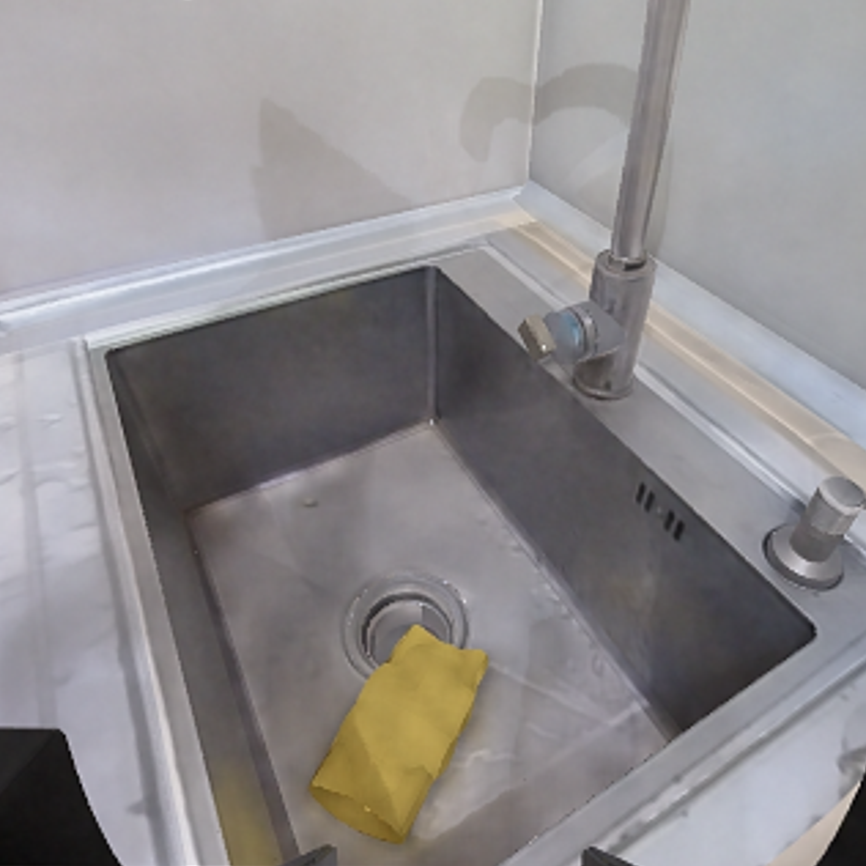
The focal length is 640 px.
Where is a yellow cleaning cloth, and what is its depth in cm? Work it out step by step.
Position in the image: (374, 771)
Endpoints: (353, 704), (451, 758)
Apparent size = √((451 − 353)² + (758 − 704)²) = 112 px
Actual size ≈ 8.5 cm
Distance from the camera = focal length × actual size / apparent size = 640 × 8.5 / 112 = 48.6 cm
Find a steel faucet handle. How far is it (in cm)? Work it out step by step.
Position in the image: (563, 330)
Endpoints: (526, 345), (594, 328)
Apparent size = √((594 − 526)² + (345 − 328)²) = 70 px
Actual size ≈ 4.8 cm
Distance from the camera = focal length × actual size / apparent size = 640 × 4.8 / 70 = 43.9 cm
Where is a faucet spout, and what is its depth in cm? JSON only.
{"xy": [667, 15], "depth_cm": 34.1}
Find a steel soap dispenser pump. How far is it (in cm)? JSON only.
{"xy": [804, 546], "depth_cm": 36.7}
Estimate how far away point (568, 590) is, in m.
0.597
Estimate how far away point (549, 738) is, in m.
0.507
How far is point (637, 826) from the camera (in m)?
0.279
